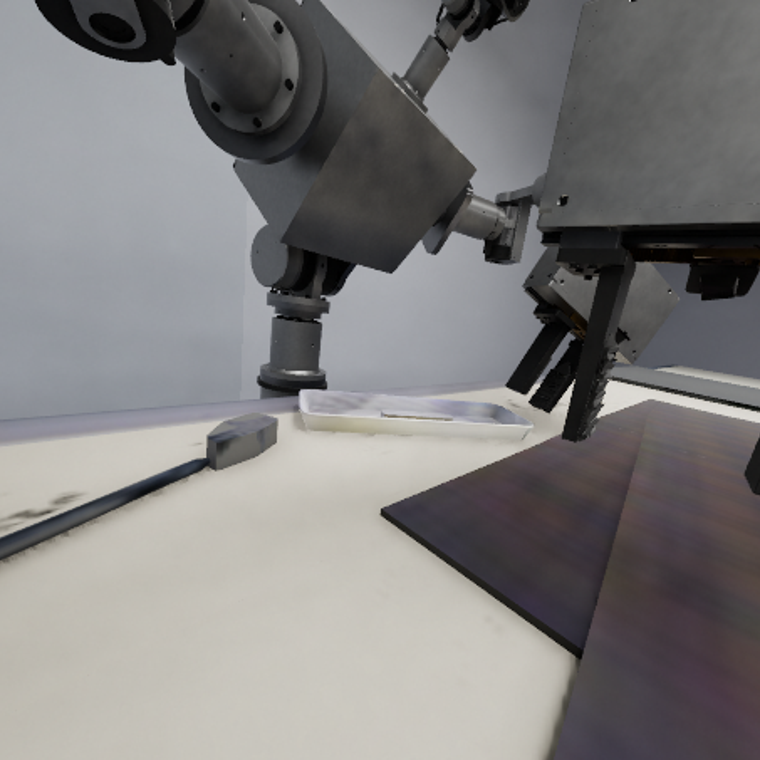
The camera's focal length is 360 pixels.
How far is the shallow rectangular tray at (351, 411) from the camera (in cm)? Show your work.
Actual span ≈ 23.3 cm
Edge pixels: (300, 409), (535, 424)
Apparent span = √((535 − 300)² + (424 − 409)²) = 235 px
Depth = focal length × actual span / apparent span = 360 × 23.3 / 235 = 35.7 cm
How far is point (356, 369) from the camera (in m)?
1.719
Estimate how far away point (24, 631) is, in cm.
10.6
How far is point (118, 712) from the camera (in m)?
0.090
